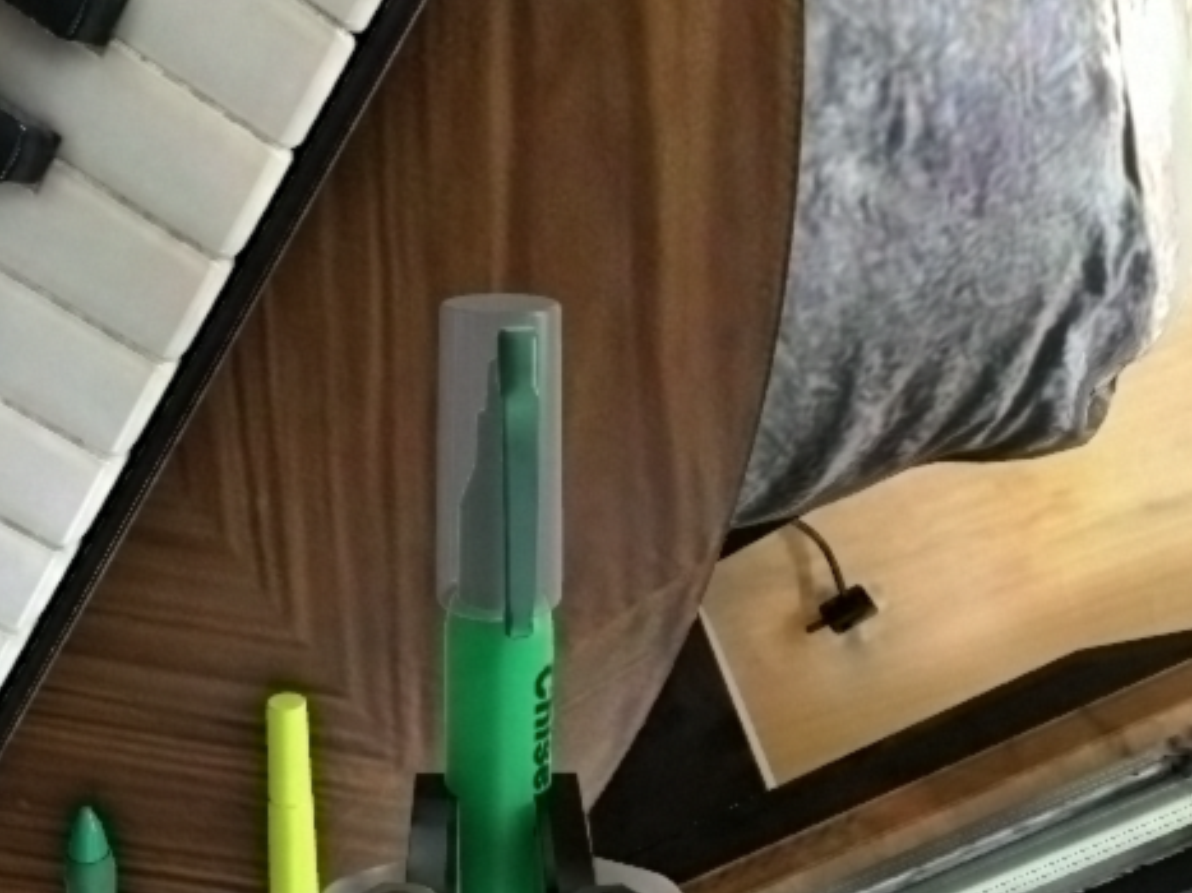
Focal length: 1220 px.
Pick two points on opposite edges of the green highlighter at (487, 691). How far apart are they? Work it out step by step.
True size ~ 1.6 cm
Opposite edges: (444, 691), (550, 691)
Size in pixels = 550 - 444 = 106 px
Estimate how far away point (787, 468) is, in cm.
76.5
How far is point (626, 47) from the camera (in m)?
0.211
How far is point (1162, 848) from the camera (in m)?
0.494
